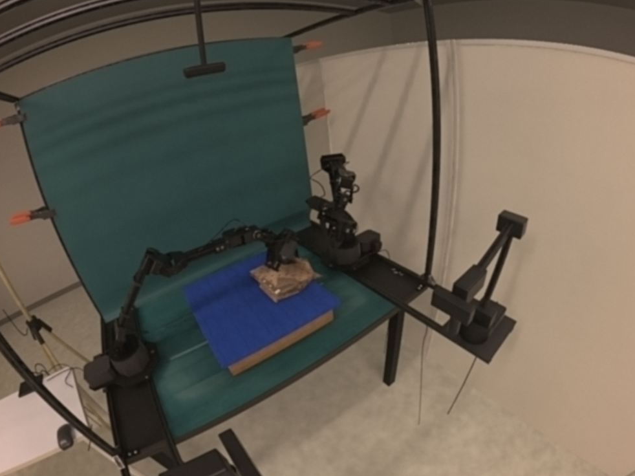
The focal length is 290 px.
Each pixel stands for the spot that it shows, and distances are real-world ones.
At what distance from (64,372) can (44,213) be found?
0.645 m

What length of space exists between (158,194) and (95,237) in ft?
1.056

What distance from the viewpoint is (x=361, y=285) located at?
1136 millimetres

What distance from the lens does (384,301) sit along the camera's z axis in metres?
1.038

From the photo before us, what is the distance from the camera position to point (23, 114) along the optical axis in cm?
60.5

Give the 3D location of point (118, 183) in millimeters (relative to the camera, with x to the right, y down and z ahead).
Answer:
(-769, -215, 944)

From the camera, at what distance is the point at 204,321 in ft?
2.957

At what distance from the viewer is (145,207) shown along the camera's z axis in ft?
3.425

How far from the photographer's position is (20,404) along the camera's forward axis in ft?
1.963

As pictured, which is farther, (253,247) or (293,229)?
(293,229)

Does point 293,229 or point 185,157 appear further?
point 293,229

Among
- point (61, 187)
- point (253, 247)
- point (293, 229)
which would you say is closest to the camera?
point (61, 187)

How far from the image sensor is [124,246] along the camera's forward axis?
1.033 m

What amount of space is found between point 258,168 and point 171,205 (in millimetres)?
425

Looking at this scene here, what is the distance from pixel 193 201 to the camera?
3.826 ft

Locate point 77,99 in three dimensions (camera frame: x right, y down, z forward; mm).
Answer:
(-862, -512, 734)

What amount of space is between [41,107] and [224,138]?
785 mm
